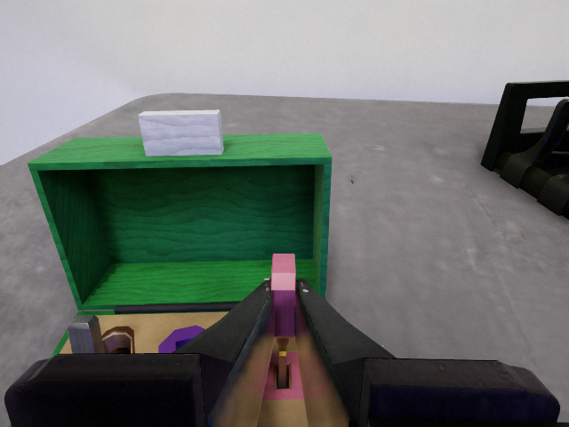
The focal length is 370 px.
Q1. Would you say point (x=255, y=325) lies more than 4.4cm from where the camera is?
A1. Yep.

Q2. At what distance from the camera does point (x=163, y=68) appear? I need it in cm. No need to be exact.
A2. Around 61cm.

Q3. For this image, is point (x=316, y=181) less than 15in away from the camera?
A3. Yep.

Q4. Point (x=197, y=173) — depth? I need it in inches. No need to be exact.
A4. I'd say 7in.

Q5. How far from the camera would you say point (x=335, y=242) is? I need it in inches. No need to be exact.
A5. It's roughly 10in from the lens.

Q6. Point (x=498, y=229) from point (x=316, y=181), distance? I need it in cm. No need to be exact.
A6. About 17cm apart.

